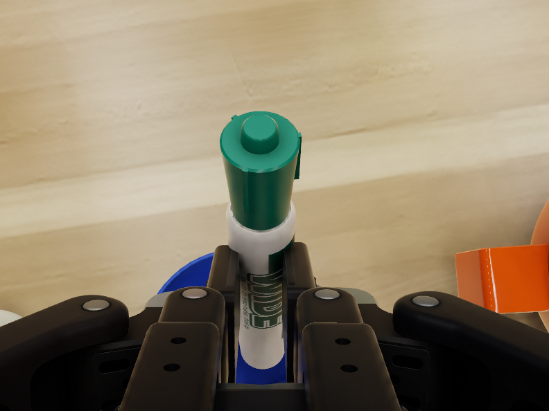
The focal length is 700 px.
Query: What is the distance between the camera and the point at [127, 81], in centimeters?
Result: 38.2 centimeters
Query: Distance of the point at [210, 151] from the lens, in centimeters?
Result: 37.7 centimeters
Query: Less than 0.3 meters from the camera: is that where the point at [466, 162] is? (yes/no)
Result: no
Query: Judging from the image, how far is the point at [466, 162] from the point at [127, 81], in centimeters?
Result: 18.8 centimeters
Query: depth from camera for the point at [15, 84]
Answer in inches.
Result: 15.0 inches
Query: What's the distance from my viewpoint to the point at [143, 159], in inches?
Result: 14.8 inches
